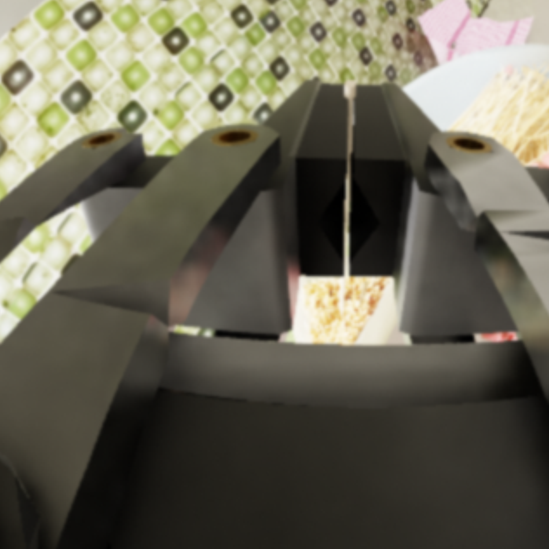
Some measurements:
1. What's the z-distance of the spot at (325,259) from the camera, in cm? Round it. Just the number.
7
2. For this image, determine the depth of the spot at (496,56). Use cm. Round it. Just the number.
44
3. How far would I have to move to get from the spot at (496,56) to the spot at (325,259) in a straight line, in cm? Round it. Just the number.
57
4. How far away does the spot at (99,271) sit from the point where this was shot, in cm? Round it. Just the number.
3
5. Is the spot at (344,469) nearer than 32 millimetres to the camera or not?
Yep
